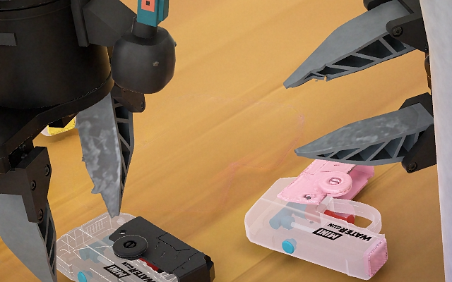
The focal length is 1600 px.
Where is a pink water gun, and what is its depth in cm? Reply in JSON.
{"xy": [299, 223], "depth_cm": 96.6}
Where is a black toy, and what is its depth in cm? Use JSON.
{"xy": [191, 264], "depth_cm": 92.9}
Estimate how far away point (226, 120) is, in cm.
113.1
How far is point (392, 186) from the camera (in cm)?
103.8
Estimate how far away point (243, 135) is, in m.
1.110
